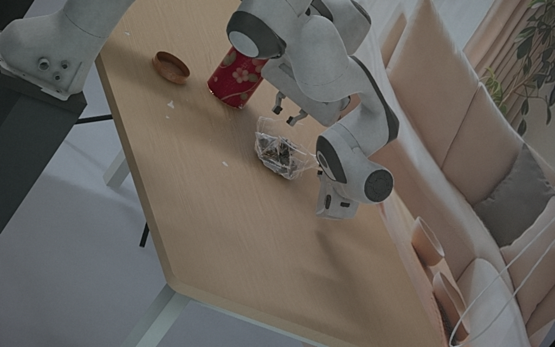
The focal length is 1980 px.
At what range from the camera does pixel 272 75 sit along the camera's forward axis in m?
4.333

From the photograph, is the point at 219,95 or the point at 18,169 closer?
the point at 18,169

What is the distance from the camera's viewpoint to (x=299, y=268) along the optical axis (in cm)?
405.1

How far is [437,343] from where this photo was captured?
414.8 centimetres

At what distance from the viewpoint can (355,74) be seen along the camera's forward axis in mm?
3872

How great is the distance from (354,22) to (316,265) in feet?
1.776

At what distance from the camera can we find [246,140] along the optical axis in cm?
438.4

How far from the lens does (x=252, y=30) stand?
12.180 ft

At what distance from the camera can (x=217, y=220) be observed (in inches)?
157.77

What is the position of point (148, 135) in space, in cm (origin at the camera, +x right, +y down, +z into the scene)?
(-26.9, -7.8, 412.4)

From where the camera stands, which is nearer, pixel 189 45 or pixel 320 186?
pixel 320 186

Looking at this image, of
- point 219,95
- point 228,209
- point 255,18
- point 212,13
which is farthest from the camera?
point 212,13

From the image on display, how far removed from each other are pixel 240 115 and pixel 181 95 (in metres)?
0.167

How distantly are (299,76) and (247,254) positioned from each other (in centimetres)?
39.2

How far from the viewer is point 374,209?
4.496m

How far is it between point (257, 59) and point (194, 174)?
42.1 cm

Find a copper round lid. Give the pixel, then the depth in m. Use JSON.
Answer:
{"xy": [175, 73], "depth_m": 4.438}

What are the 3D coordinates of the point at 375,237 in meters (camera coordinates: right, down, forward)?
(0.216, 0.142, 4.378)

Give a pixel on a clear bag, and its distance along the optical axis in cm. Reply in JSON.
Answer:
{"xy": [298, 135], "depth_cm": 439.1}
